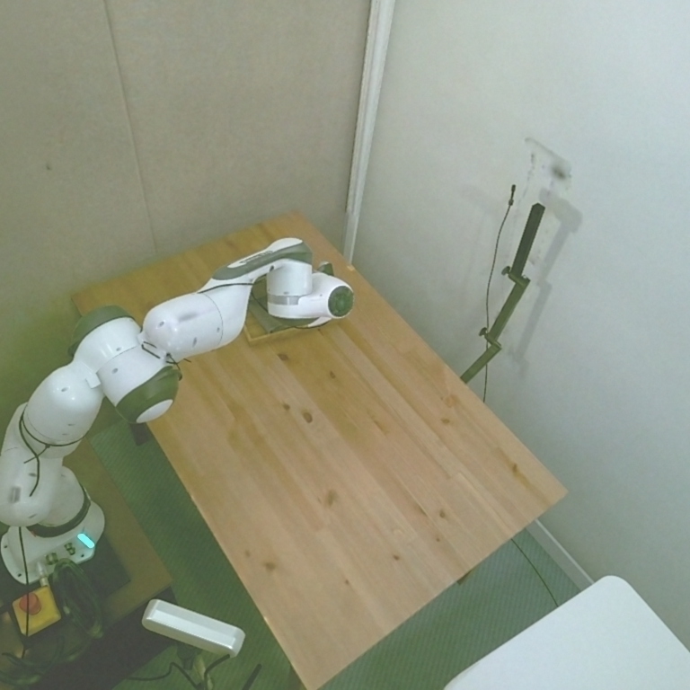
Can you tell me which is farther away, pixel [189, 597] or pixel [99, 475]?
pixel [189, 597]
depth from camera for pixel [251, 361]
Answer in centimetres.
Approximately 162 cm.
Seen from the camera, which is farther off, pixel [420, 426] or pixel [355, 296]?
Pixel [355, 296], I'd say.
If you measured straight from pixel [189, 597] to pixel [420, 426] with a ruler, what would you get in centimetres?
Around 98 cm.
What's the camera's distance to pixel [63, 179] in centimetres?
149 cm or so.
How far away from the viewer does pixel [293, 345] sit in centimetres?
I'd say 167 cm.
Distance from pixel [355, 296] to pixel [293, 345] in centimetres?
26 cm
